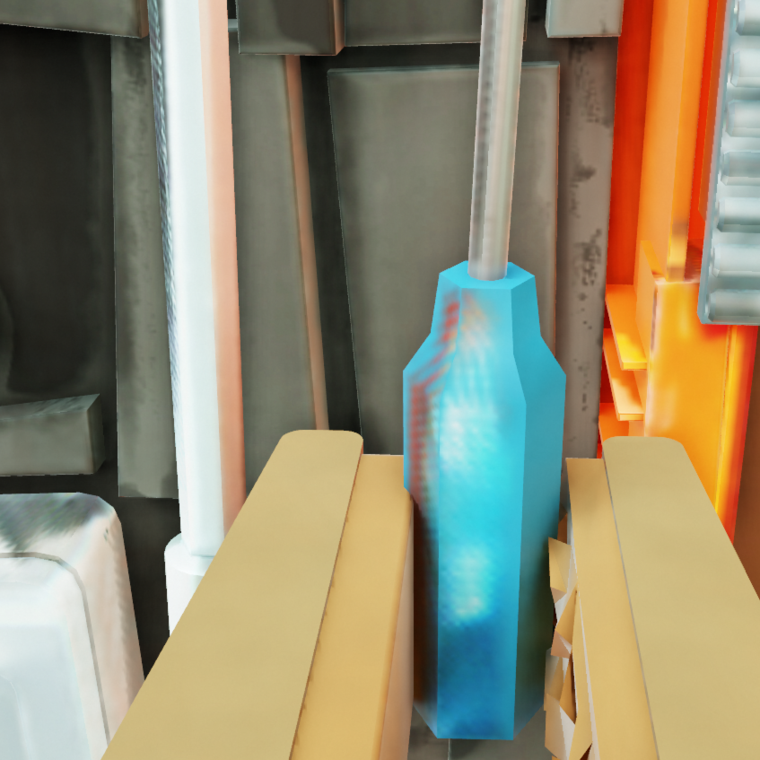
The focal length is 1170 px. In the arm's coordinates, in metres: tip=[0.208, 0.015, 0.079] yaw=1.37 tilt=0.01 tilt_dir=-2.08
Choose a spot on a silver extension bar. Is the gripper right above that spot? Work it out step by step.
Silver extension bar: at (217, 441)
Going straight down, the gripper lands at: (488, 345)
Offset right in the image ≈ -0.017 m
Offset up in the image ≈ 0.000 m
Image right, in the arm's axes = (cos(yaw), sin(yaw)) = (cos(1.37), sin(1.37)) = (0.199, 0.980)
Image up, in the arm's axes = (-sin(yaw), cos(yaw)) = (-0.980, 0.199)
Move = offset right · image right + offset up · image up = -0.017 · (0.199, 0.980) + 0.000 · (-0.980, 0.199) = (-0.003, -0.017) m
Goal = tip + move = (0.208, 0.015) + (-0.003, -0.017) = (0.205, -0.002) m
Length of the move = √((-0.003)² + (-0.017)²) = 0.017 m
Lined up (within 0.02 m)? 0.017 < 0.02, so yes
